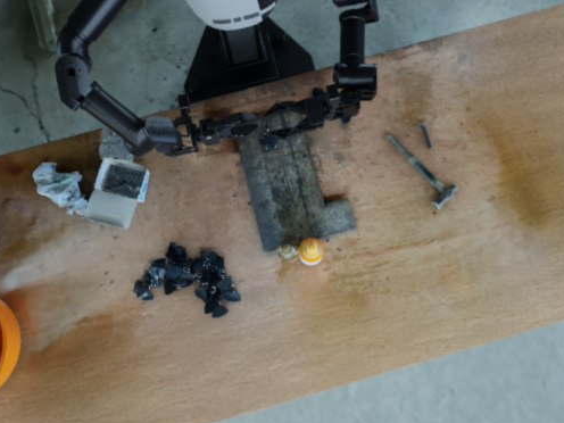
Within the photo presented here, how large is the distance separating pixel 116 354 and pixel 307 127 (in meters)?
0.892

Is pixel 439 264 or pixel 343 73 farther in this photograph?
pixel 439 264

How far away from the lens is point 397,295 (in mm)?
1626

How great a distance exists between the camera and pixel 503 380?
2.315 metres

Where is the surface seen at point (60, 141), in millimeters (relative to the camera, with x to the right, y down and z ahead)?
(-732, -231, 1754)

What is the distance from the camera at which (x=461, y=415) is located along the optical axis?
2.290 metres

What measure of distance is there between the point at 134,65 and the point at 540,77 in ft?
6.111

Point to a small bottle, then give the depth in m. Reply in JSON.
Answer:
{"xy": [289, 257], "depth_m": 1.535}

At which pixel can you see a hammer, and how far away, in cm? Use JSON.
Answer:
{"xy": [444, 197], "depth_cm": 165.7}

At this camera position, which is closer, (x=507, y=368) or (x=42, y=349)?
(x=42, y=349)

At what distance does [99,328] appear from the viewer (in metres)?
1.628

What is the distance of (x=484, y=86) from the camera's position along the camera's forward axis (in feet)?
5.761

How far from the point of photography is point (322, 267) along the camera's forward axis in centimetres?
164.8

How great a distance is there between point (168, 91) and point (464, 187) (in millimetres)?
1570

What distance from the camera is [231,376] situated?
1589mm

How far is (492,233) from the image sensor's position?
1.657 m

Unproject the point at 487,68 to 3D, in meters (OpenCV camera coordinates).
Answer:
(0.688, -0.478, 1.769)

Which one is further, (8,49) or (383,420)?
(8,49)

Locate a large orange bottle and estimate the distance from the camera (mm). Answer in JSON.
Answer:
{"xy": [314, 247], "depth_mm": 1478}

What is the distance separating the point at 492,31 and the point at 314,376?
1.287 meters

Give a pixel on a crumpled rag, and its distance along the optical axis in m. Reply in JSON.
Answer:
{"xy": [65, 189], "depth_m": 1.663}
